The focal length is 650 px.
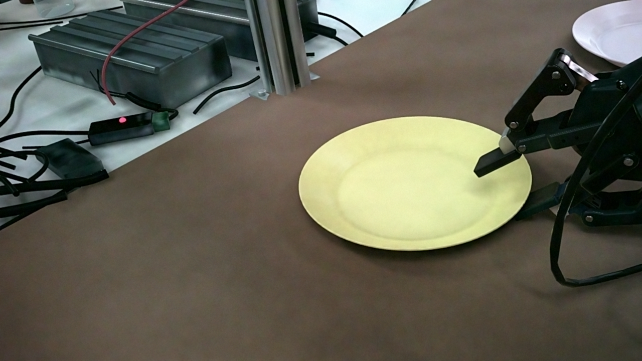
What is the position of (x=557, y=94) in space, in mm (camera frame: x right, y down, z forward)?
(152, -55, 420)

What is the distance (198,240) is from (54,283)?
113 mm

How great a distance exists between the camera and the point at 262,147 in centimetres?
63.1

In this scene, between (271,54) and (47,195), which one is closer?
(47,195)

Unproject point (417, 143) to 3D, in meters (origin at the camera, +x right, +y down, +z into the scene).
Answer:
(0.087, -0.034, 0.591)

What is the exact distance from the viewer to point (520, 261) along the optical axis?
46.1 cm

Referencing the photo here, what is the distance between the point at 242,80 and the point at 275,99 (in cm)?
9.7

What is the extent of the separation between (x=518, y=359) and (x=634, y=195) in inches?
6.11

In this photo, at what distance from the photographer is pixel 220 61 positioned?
2.517ft

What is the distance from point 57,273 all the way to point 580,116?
401mm

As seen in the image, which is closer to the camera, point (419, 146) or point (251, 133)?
point (419, 146)

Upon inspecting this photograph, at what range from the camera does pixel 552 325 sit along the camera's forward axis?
411 millimetres

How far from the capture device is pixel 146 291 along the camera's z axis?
18.98 inches

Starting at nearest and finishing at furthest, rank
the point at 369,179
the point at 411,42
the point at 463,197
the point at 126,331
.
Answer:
the point at 126,331, the point at 463,197, the point at 369,179, the point at 411,42

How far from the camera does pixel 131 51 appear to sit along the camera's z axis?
75.4cm

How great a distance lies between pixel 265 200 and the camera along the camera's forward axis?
0.559m

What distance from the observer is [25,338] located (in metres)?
0.456

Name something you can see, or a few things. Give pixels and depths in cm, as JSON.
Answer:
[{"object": "yellow plate", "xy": [436, 206], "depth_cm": 51.7}, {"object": "small black box", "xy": [150, 123], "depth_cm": 68.7}]
